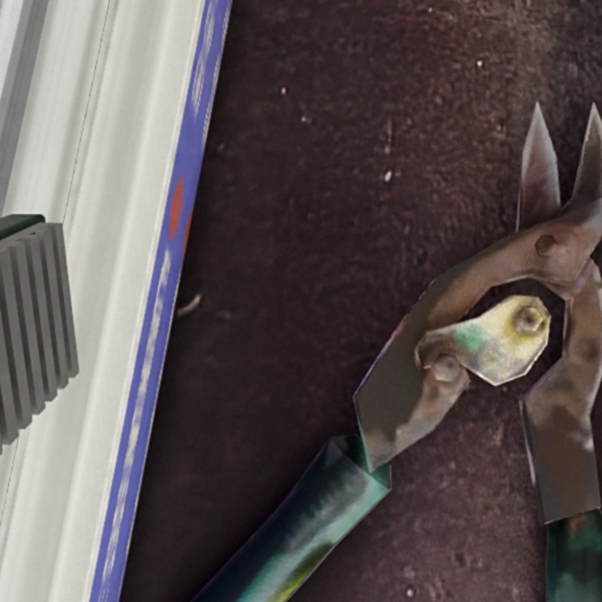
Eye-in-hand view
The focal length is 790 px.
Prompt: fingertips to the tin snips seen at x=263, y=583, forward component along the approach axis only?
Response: 10.0 centimeters

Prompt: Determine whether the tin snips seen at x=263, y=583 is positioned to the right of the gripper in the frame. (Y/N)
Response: N

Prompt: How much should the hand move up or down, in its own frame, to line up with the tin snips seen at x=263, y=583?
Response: 12.8 centimeters down

